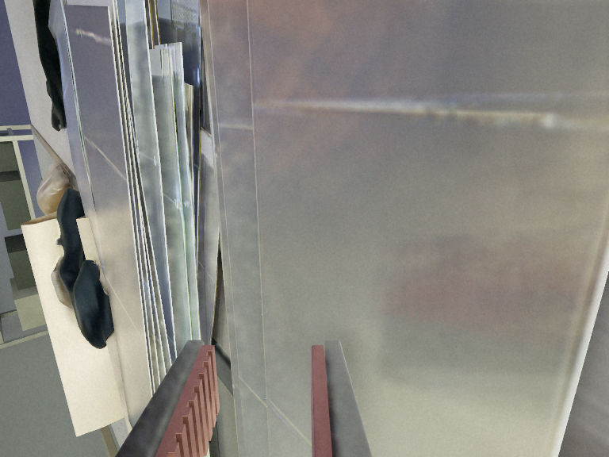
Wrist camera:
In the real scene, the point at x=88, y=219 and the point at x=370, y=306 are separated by 38.1 cm, point to point.
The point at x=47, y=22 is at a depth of 41.3 cm.
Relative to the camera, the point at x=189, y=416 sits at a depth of 7.4 cm.
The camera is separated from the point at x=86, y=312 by 41.5 cm.
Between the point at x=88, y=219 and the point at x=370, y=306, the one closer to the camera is the point at x=370, y=306.
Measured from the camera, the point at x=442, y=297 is 8.0 cm away.
